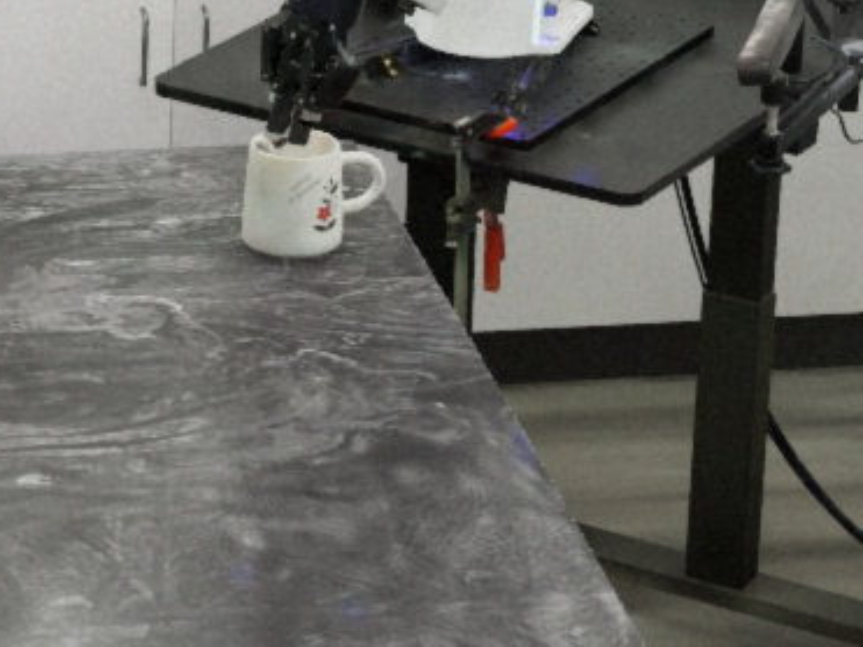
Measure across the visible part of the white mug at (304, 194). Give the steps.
True size ≈ 13.3 cm
Opposite edges: (244, 189), (374, 200)
Size in pixels = √((374 - 244)² + (200 - 189)²) = 130 px
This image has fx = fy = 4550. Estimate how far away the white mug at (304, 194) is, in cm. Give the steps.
Distance = focal length · true size / size in pixels = 4550 · 13.3 / 130 = 465.5 cm
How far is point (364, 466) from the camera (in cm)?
405.6
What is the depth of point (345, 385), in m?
4.217
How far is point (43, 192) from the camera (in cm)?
463.8
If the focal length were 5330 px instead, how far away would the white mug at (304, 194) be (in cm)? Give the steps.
Distance = focal length · true size / size in pixels = 5330 · 13.3 / 130 = 545.3 cm
